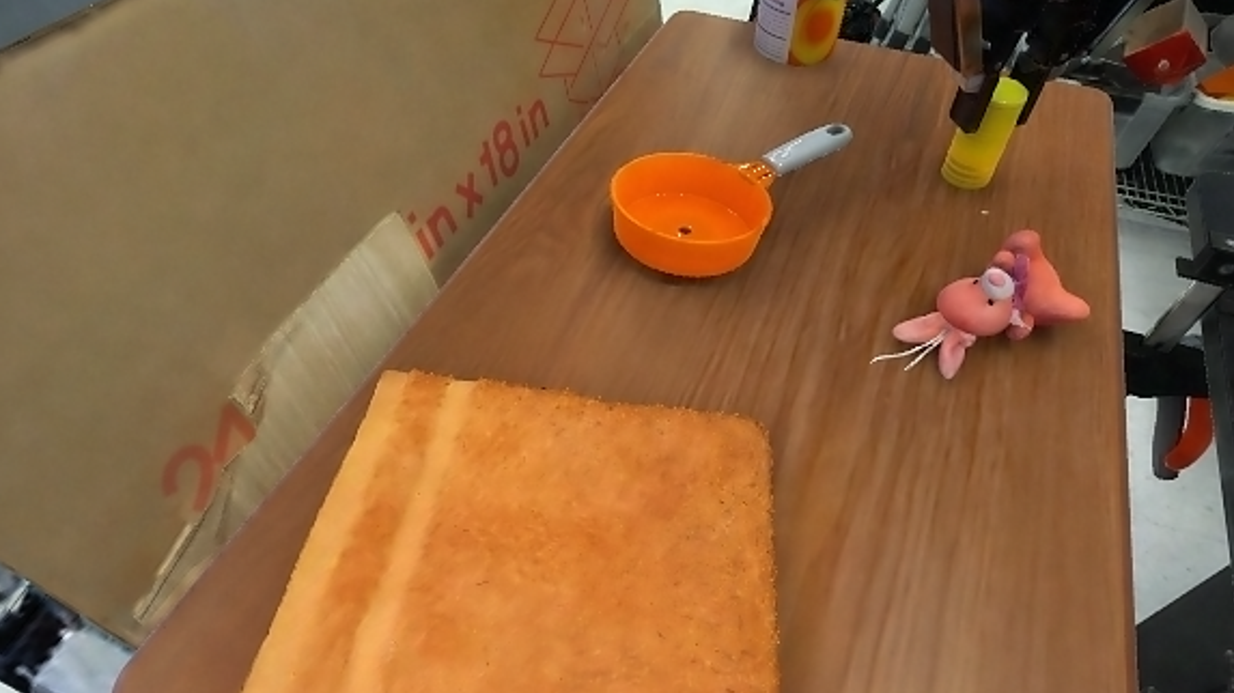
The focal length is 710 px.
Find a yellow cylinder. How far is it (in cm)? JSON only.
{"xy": [1006, 102], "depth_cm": 39.6}
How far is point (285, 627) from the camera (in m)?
0.230
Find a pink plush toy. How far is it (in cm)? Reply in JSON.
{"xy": [968, 302], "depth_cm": 34.5}
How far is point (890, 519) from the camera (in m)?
0.297
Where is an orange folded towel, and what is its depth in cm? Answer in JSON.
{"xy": [444, 657], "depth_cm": 23.5}
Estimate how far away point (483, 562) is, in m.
0.254
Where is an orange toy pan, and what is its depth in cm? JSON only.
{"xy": [724, 205], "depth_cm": 42.7}
